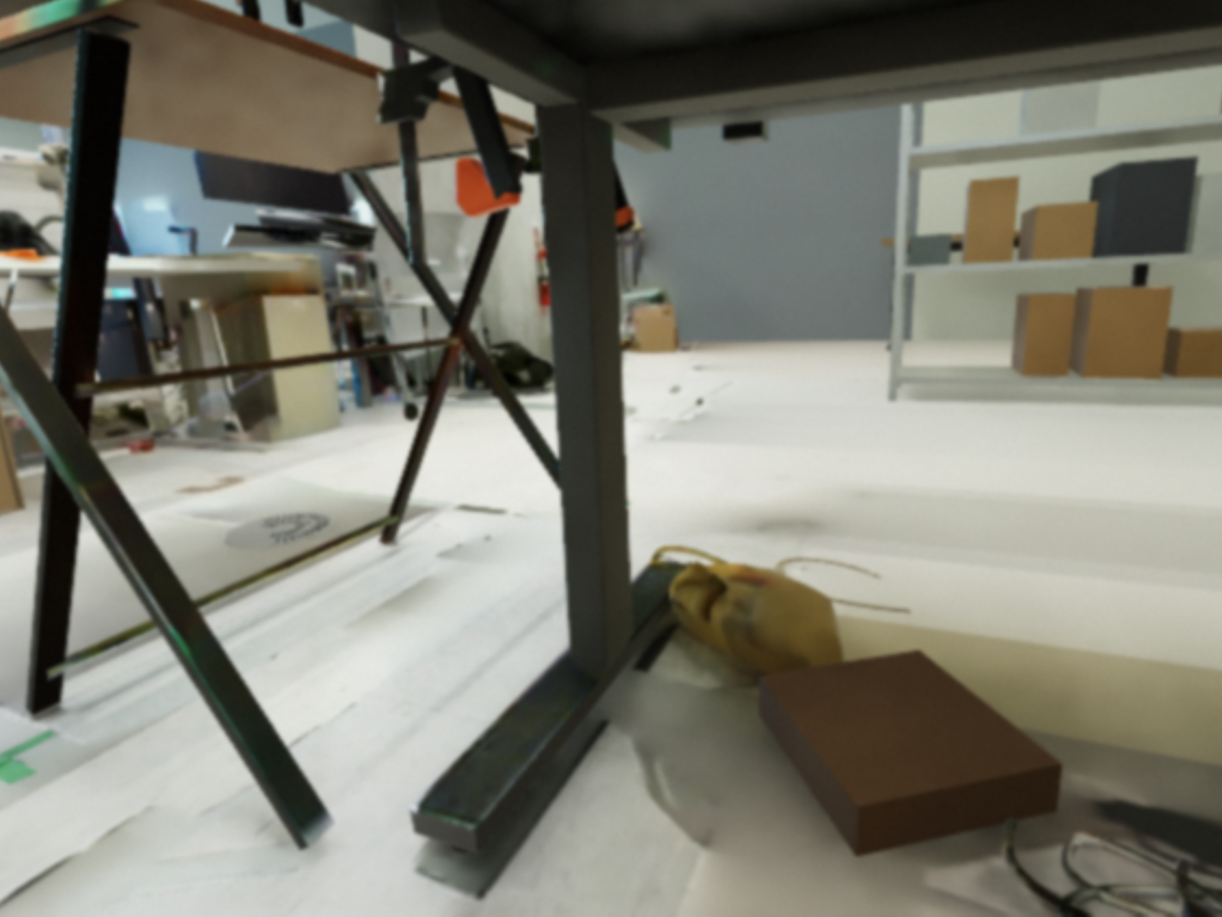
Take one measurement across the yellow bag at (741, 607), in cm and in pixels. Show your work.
Real size ≈ 24.8 cm
Opposite edges: (676, 578), (842, 654)
Apparent size = sqrt((842 - 676)^2 + (654 - 578)^2) = 183 px
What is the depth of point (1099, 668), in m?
0.841
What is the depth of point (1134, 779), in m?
0.656
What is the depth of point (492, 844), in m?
0.609
